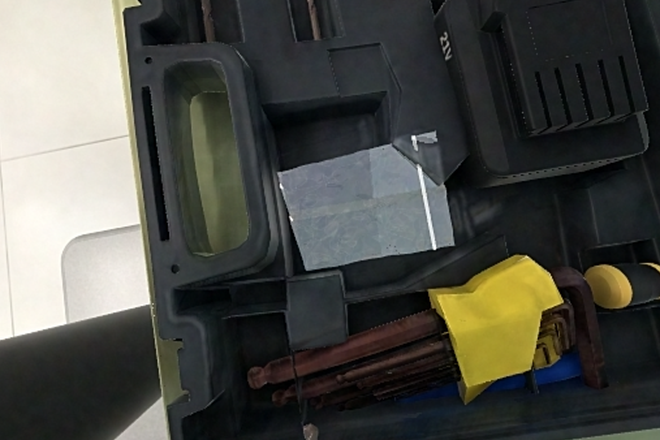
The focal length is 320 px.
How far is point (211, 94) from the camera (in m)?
0.20
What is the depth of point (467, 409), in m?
0.15
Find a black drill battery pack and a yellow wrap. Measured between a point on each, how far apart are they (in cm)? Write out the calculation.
Black drill battery pack: at (566, 78), depth ≈ 13.5 cm
Yellow wrap: at (478, 320), depth ≈ 13.5 cm
Gap in the image plane ≈ 10.8 cm
Depth gap = 13.5 - 13.5 = 0.0 cm
Straight-line distance = √(gap in the image plane² + depth gap²) = √(10.8² + 0.0²) = 10.8 cm
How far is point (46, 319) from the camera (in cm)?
96.3
